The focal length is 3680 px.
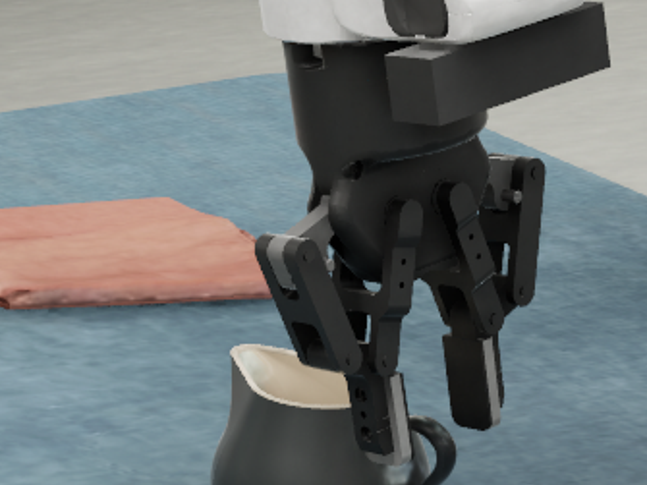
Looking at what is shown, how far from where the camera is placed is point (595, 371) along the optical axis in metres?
1.74

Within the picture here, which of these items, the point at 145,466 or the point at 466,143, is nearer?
the point at 466,143

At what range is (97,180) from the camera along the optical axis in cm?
201.9

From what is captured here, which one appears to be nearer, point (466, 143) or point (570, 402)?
point (466, 143)

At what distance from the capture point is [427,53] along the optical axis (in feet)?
4.40

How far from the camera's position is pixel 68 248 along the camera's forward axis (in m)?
1.87

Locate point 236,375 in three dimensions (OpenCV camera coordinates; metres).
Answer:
(-0.036, 0.055, 1.515)

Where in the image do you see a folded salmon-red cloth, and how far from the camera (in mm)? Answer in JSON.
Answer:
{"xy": [155, 252], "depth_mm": 1864}

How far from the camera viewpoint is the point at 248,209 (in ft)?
6.47

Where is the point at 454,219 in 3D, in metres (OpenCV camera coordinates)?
(0.051, -0.009, 1.429)

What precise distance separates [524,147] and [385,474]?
646mm

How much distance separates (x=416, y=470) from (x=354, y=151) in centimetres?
16.2

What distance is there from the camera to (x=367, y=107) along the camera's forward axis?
1.39m

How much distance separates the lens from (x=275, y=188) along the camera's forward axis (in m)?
2.01

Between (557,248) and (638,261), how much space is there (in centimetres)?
4.5

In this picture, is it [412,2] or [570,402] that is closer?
[412,2]

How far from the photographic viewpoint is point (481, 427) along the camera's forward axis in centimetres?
146.8

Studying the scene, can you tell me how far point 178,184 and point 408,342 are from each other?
286mm
